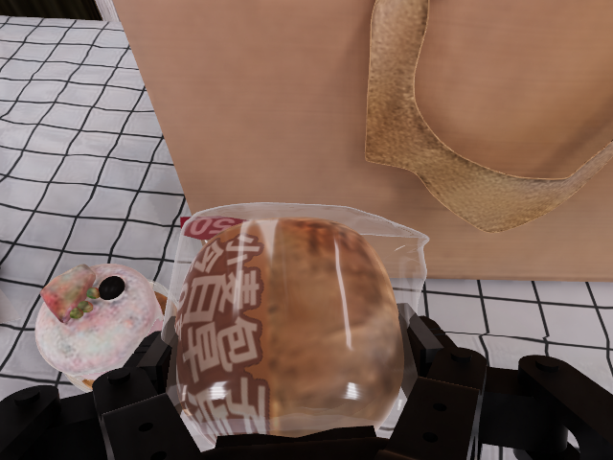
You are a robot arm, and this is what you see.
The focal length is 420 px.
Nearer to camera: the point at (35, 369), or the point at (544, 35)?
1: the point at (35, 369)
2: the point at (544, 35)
2
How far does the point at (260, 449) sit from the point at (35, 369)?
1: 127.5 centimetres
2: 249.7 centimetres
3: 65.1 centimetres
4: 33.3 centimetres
4
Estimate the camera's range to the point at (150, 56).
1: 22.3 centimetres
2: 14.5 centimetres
1
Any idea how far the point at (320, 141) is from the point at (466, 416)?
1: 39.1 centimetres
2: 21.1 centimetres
2
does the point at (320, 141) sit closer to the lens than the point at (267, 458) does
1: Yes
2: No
2
